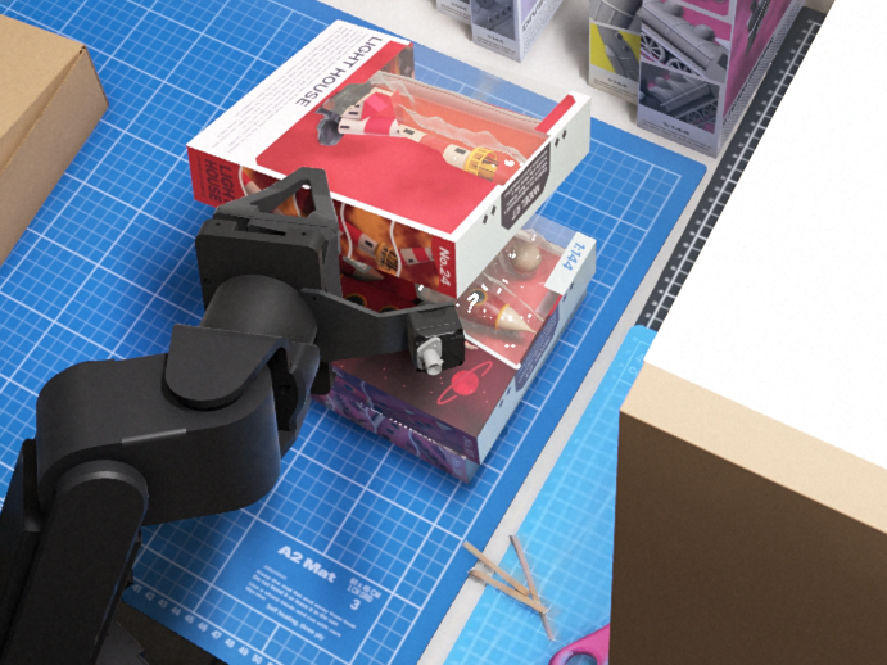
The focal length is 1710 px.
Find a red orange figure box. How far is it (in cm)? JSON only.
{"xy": [435, 138], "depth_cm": 96.6}
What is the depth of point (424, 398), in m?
1.015
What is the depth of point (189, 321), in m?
1.147
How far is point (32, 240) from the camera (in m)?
1.193
